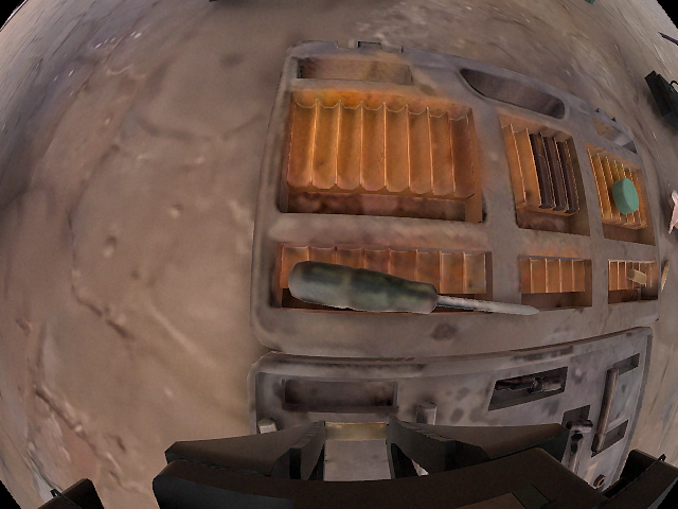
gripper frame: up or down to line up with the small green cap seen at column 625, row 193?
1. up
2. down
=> 1
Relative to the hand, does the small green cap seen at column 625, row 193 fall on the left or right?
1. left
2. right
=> 2
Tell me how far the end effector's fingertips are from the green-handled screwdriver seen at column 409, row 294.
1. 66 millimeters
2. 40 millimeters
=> 1
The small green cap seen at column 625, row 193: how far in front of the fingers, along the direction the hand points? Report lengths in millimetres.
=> 18 millimeters.
